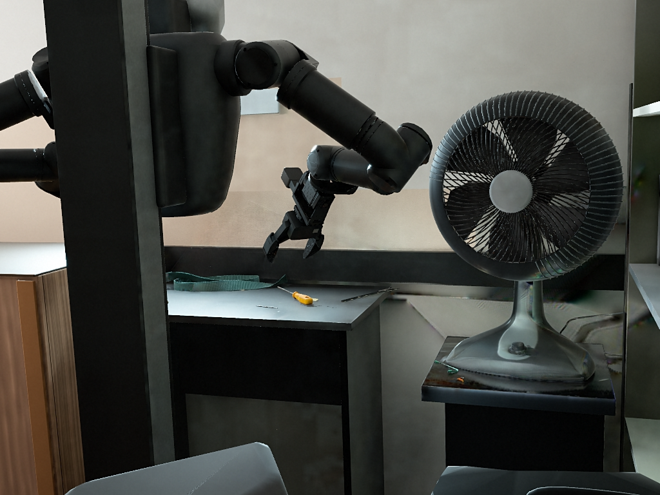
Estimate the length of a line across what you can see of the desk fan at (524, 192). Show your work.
Actual size: about 61.2 cm
Edge pixels: (495, 374), (541, 92)
Size in the image = sqrt((541 - 495)^2 + (374 - 92)^2) = 286 px
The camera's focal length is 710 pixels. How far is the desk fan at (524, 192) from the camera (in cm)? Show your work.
Depth = focal length * actual size / size in the image = 710 * 61.2 / 286 = 151.9 cm
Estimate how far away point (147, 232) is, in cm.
122.5
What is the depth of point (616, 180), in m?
1.45
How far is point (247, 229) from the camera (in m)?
2.04
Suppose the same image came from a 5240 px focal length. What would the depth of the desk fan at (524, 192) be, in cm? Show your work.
Depth = focal length * actual size / size in the image = 5240 * 61.2 / 286 = 1121.3 cm
